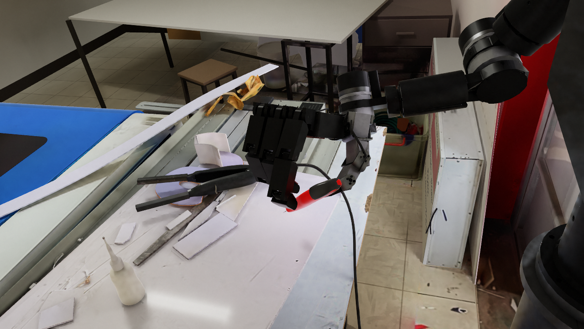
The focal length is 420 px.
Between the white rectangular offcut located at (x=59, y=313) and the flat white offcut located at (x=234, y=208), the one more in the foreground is the white rectangular offcut.
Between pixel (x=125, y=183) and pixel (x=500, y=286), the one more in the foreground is pixel (x=125, y=183).
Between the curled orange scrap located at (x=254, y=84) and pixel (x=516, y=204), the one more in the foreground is the curled orange scrap located at (x=254, y=84).
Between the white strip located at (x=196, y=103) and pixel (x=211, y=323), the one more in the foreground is pixel (x=211, y=323).
